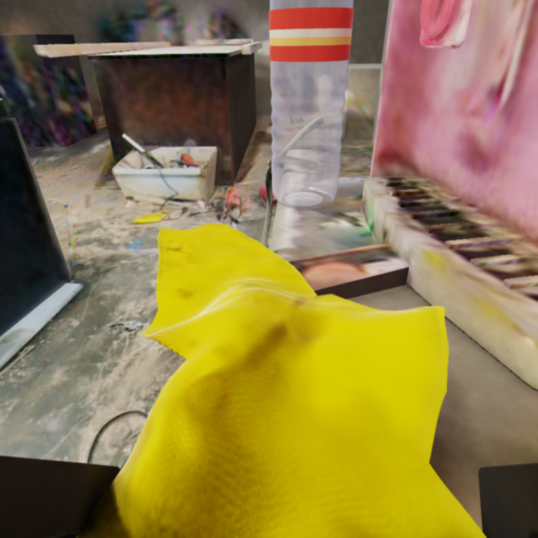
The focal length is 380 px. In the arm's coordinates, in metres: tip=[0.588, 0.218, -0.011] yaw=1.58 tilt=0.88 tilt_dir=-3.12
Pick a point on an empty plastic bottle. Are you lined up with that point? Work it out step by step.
Empty plastic bottle: pixel (326, 35)
Where the gripper would land if it went straight down: below the picture
Offset right in the picture ≈ 0.033 m
Offset up in the picture ≈ 0.267 m
Picture right, in the arm's axes = (cos(yaw), sin(yaw)) = (cos(1.58), sin(1.58)) = (-0.009, 1.000)
Picture up, in the arm's axes = (-sin(yaw), cos(yaw)) = (-1.000, -0.009)
Move = offset right × picture right + offset up × picture up = 0.033 × (-0.009, 1.000) + 0.267 × (-1.000, -0.009) = (-0.267, 0.031) m
Target = tip + move = (0.588, 0.218) + (-0.267, 0.031) = (0.321, 0.249) m
Distance to move = √((-0.267)² + 0.031²) = 0.269 m
Lined up (within 0.02 m)? 0.269 ≥ 0.02, so no
